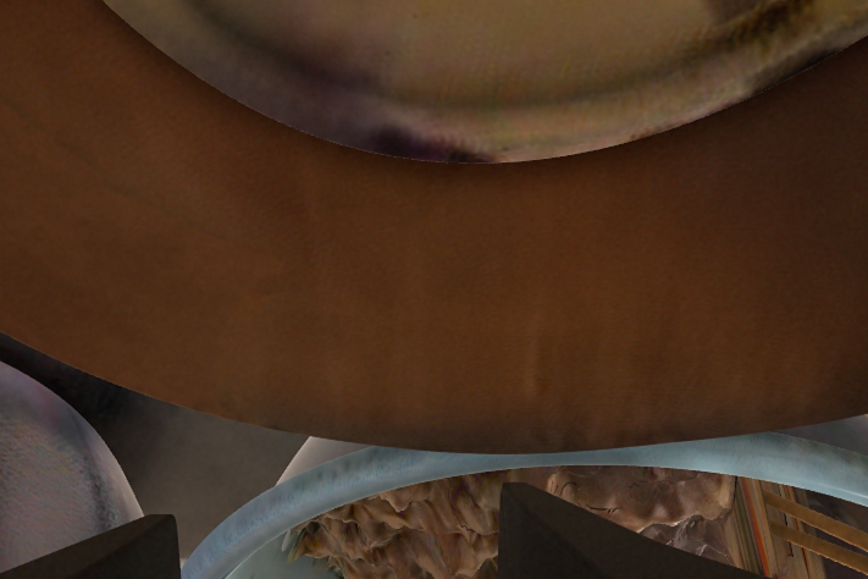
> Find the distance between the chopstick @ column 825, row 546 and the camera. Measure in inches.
14.5 in
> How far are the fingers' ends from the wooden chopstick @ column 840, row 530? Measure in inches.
12.4 in
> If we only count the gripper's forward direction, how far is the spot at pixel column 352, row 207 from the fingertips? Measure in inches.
4.7 in
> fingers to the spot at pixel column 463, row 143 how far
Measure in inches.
4.1 in
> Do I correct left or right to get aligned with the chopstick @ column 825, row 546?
right
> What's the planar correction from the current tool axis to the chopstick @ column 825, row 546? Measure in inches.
right 6.9 in, down 5.9 in
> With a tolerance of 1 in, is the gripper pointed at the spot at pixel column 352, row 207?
yes
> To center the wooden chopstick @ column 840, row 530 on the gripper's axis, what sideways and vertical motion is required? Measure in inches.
right 6.8 in, down 5.4 in
